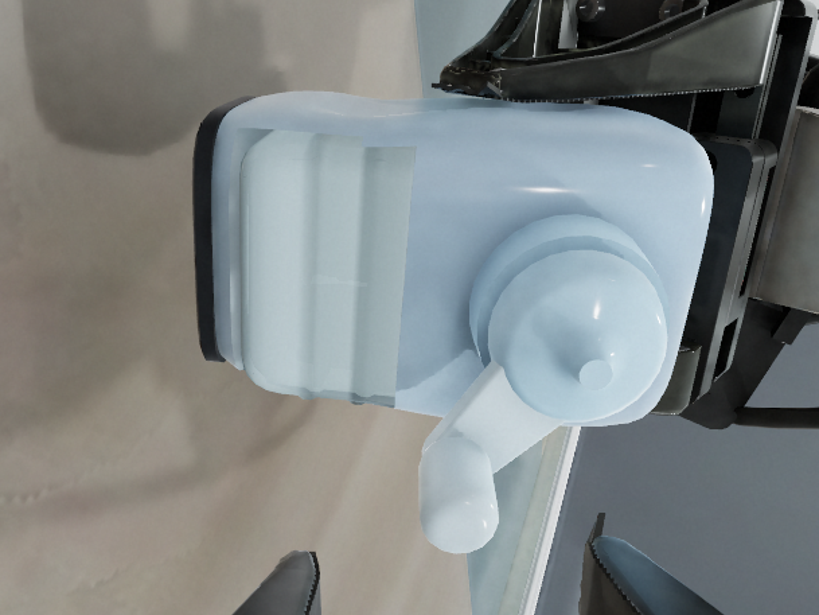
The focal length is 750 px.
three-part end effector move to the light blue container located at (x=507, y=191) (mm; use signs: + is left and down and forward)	[-10, -35, +48]
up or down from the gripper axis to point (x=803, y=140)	up
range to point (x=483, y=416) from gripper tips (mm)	30
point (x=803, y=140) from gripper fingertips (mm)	163
